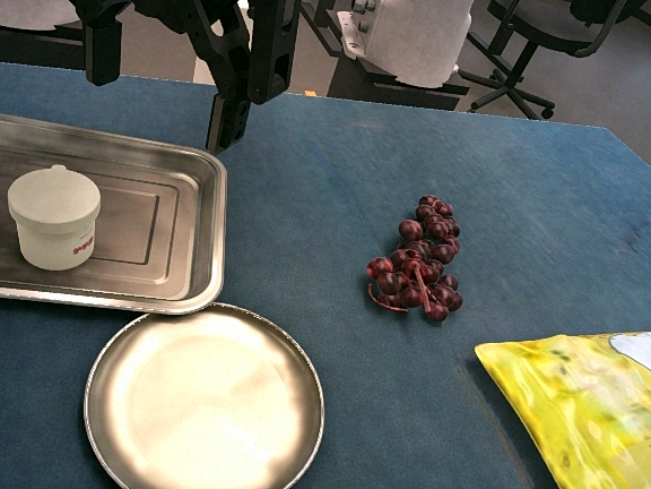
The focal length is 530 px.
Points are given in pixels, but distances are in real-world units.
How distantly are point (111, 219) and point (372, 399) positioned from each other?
23.4 cm

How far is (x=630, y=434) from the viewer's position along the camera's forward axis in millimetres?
347

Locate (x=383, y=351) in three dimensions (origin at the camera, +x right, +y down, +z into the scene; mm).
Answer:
(42, 78, 387)

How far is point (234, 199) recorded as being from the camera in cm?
46.0

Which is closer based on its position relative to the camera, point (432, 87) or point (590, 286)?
point (590, 286)

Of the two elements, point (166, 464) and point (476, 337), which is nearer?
point (166, 464)

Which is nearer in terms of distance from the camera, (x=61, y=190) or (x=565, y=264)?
(x=61, y=190)

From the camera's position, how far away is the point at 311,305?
0.398 metres

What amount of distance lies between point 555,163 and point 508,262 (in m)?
0.261

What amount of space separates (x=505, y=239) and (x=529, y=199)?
10.1cm

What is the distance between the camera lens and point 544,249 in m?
0.548

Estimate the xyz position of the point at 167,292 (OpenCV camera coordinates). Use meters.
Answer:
(-0.110, 0.033, 0.364)

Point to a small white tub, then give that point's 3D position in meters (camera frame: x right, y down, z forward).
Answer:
(60,258), at (-0.173, 0.009, 0.340)

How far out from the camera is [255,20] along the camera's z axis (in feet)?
0.827

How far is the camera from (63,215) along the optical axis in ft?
1.048

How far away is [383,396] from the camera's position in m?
0.358

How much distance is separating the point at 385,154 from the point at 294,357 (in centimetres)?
31.1

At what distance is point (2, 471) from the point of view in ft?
0.845
